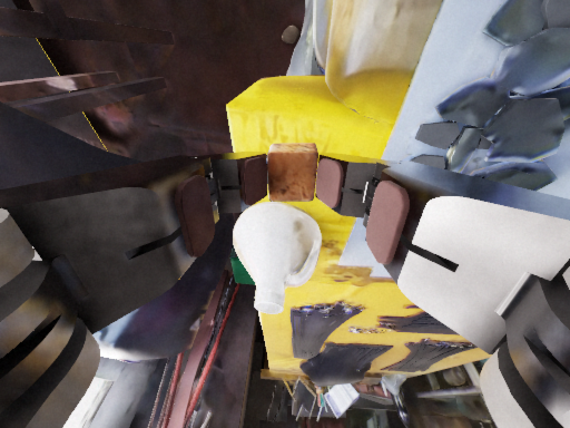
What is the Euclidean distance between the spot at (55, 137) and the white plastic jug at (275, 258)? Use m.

0.649 meters

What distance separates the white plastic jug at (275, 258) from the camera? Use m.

0.269 meters

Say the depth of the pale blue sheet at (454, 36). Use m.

0.157 meters

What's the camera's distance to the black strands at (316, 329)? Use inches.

27.2 inches

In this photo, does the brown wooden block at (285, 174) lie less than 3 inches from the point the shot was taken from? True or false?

False

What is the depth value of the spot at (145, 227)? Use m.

0.049 meters

